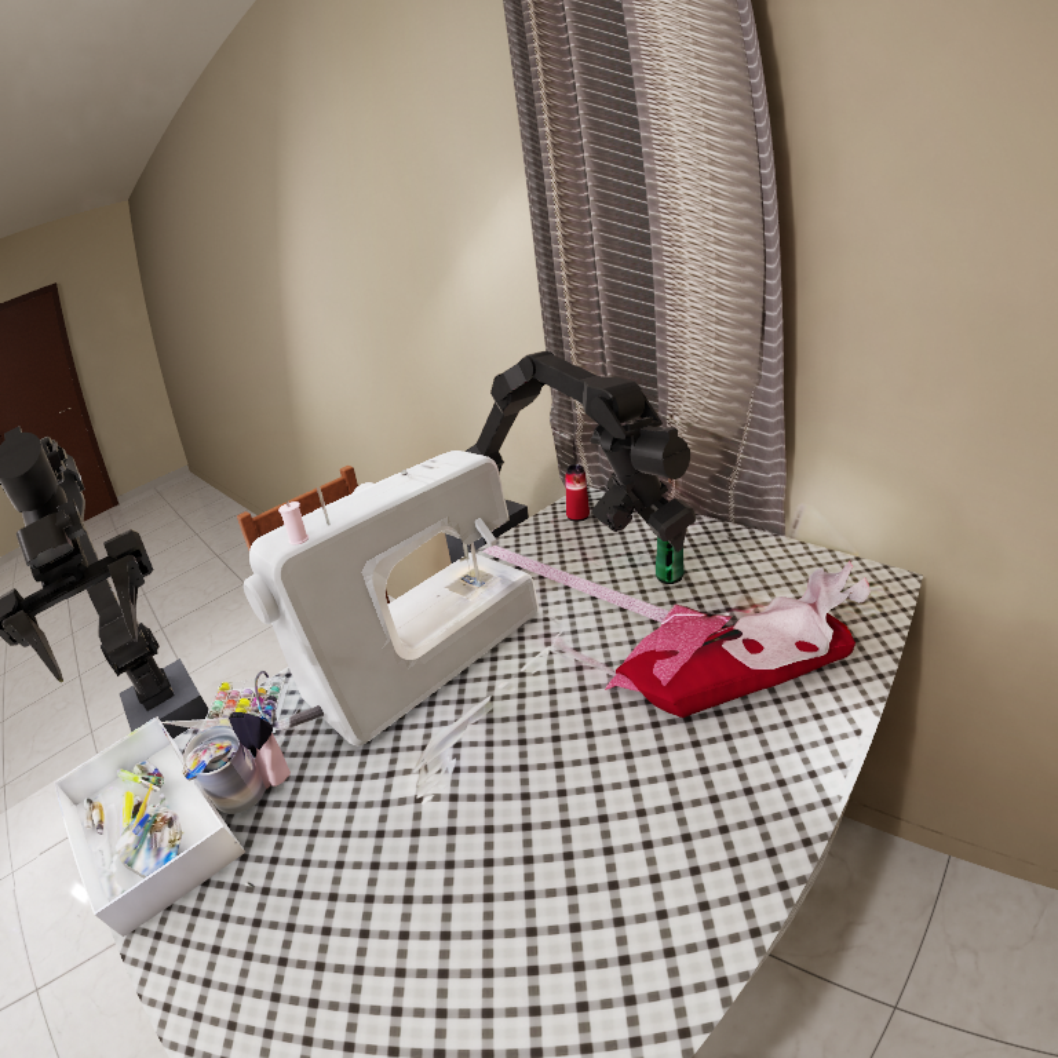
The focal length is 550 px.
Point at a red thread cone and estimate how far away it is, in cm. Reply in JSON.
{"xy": [573, 488], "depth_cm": 111.0}
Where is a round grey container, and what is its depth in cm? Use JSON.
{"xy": [230, 772], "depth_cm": 53.6}
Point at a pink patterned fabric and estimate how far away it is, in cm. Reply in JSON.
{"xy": [688, 638], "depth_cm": 73.4}
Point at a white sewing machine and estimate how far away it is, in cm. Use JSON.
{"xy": [385, 661], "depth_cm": 66.5}
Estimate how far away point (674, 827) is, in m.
0.510
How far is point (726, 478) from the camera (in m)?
1.034
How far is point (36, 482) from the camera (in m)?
0.370
